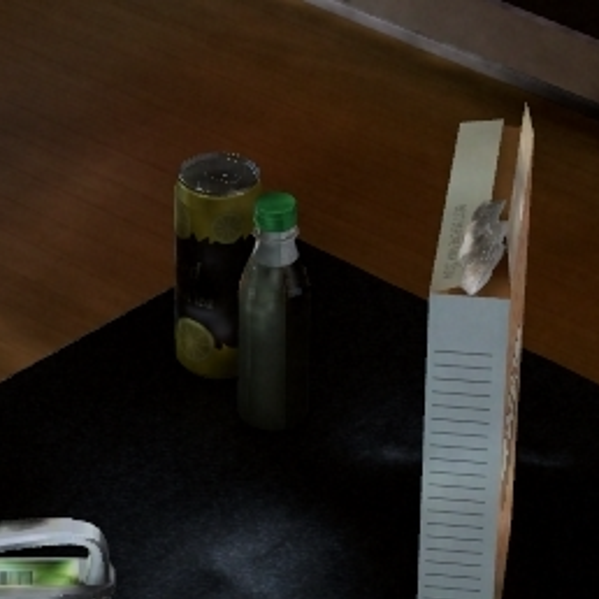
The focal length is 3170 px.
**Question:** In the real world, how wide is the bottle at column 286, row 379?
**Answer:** 5 centimetres

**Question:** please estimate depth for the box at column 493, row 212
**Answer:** 176 centimetres

